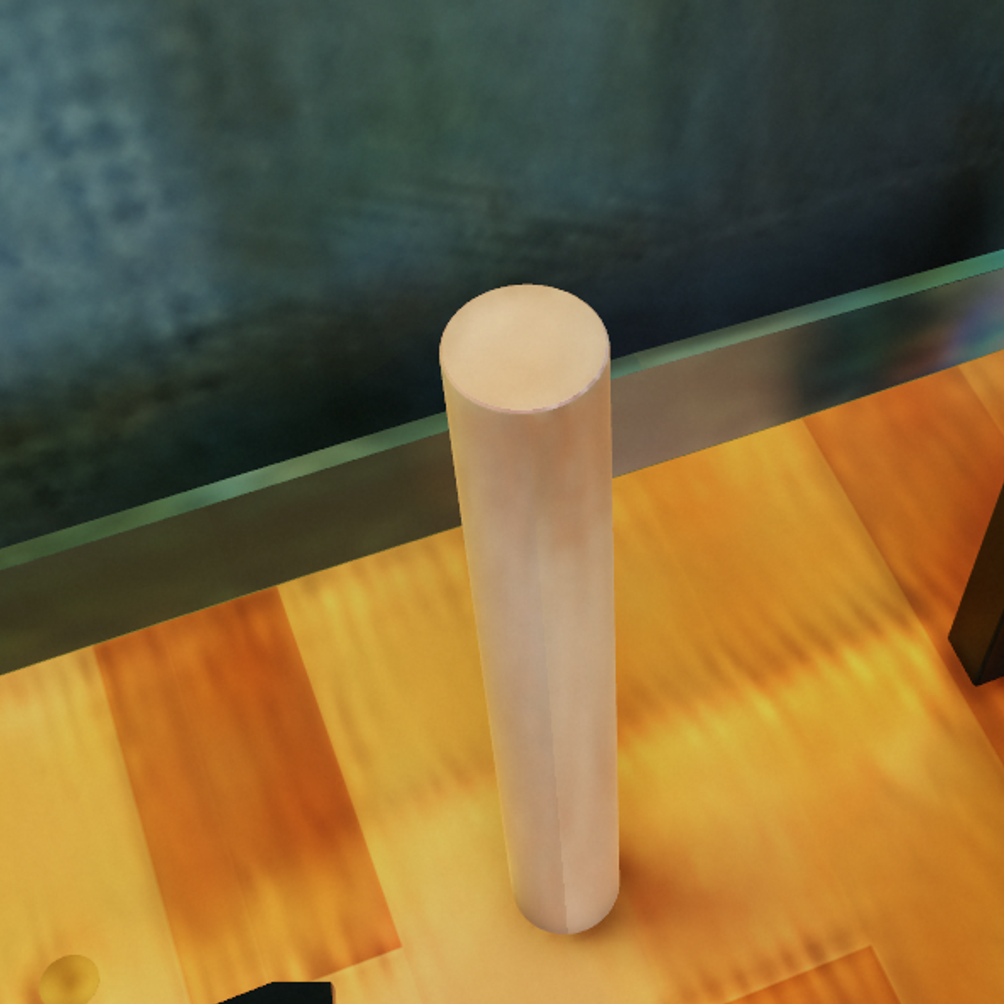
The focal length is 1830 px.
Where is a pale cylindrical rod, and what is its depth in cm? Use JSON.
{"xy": [540, 526], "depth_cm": 17.2}
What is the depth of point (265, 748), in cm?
27.0
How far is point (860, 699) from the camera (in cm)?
27.6
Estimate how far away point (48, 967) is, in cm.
25.0
